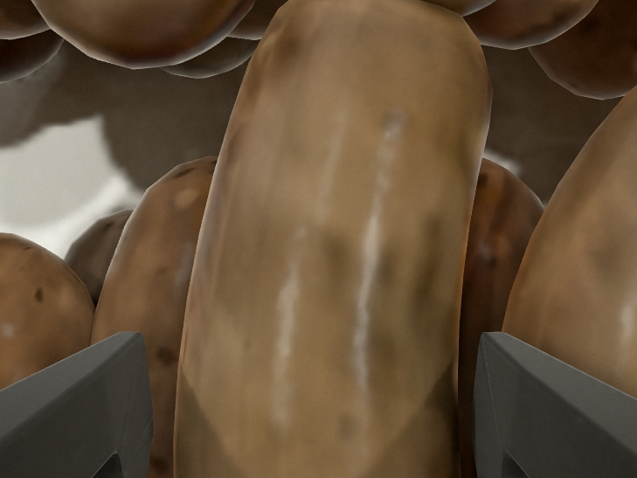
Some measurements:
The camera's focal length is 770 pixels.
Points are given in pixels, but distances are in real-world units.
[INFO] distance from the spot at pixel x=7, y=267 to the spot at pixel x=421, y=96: 6.2cm.
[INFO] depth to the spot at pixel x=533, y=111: 16.0cm.
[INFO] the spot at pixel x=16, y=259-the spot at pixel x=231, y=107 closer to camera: The spot at pixel x=16, y=259.
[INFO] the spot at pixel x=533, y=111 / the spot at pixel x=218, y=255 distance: 9.7cm.
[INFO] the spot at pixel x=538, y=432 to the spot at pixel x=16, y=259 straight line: 7.6cm.
